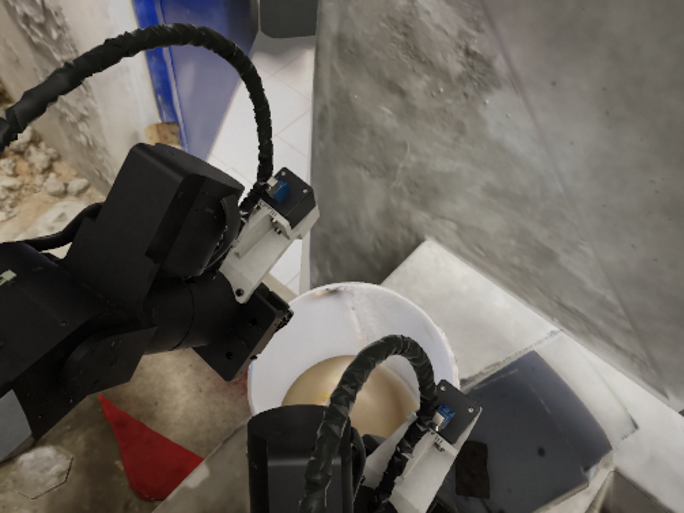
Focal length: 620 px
### Is the small dark sandpaper near (479, 483) more than 40 inches from where the picture was taken? Reply YES or NO.
NO

### distance from camera to the red flat triangle near (163, 459), in inches? No need to be exact. Answer in a sentence.
It's 58 inches away.

### the depth at pixel (619, 336), in inches? No need to be exact. Tell me briefly.
Roughly 29 inches.

### Which is closer to where the photo was taken from, pixel (22, 342) or pixel (249, 387)? Answer in a sentence.
Pixel (22, 342) is closest.

### Depth check: is pixel (469, 359) in front of pixel (348, 324) from the camera's point of view? Reply YES or NO.
NO

### Tell me how far it is between pixel (348, 324) and the red flat triangle near (163, 459). Give it in inches. No need to be exact. Tell me briefly.
40 inches

